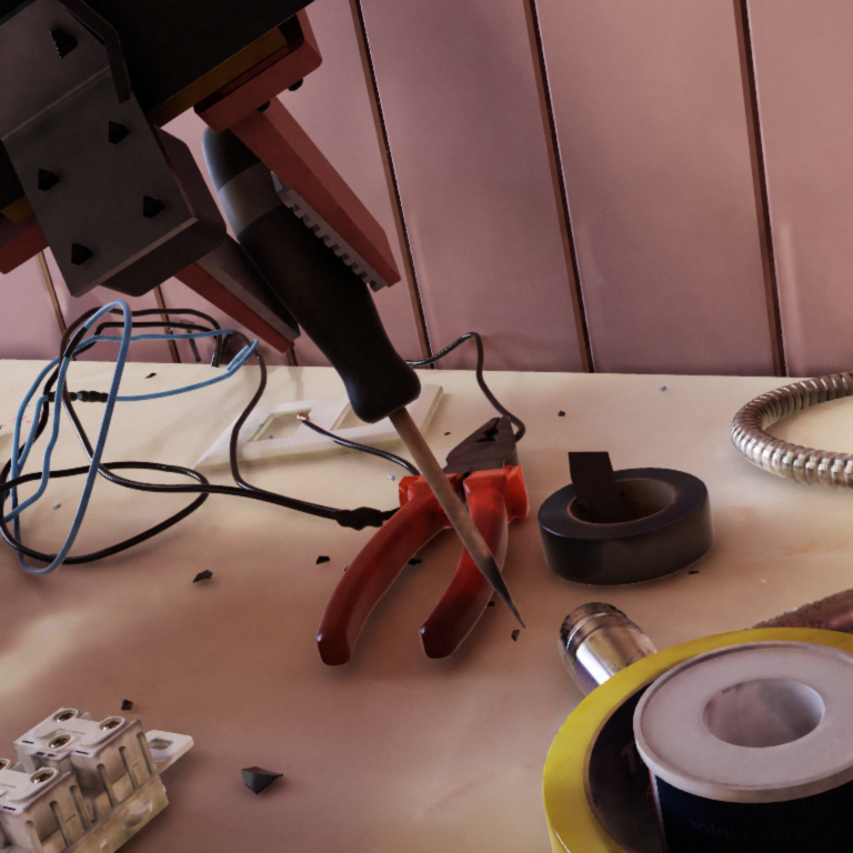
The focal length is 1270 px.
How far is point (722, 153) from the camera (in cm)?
61.8
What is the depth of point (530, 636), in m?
0.43
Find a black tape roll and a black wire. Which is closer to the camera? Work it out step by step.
Black tape roll: pixel (659, 520), depth: about 46.0 cm
Black wire: pixel (79, 561), depth: about 56.5 cm
Depths: 46.0 < 56.5
Answer: black tape roll
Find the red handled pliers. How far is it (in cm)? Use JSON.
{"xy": [373, 583], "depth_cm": 46.6}
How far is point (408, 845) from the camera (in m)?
0.34
